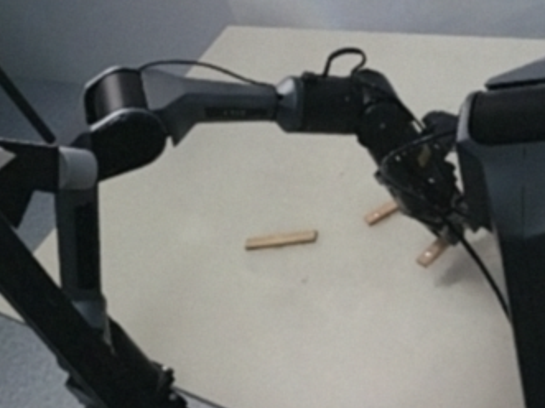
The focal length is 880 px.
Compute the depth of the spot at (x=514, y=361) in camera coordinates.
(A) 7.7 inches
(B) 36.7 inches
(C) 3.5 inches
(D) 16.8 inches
B
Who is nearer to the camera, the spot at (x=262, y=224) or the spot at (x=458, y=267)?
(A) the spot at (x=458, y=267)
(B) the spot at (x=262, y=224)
A
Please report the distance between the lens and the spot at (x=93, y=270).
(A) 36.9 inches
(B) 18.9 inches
A
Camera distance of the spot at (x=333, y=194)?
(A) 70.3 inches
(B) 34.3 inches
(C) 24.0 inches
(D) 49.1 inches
D
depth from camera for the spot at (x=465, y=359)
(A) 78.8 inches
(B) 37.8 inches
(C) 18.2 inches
B
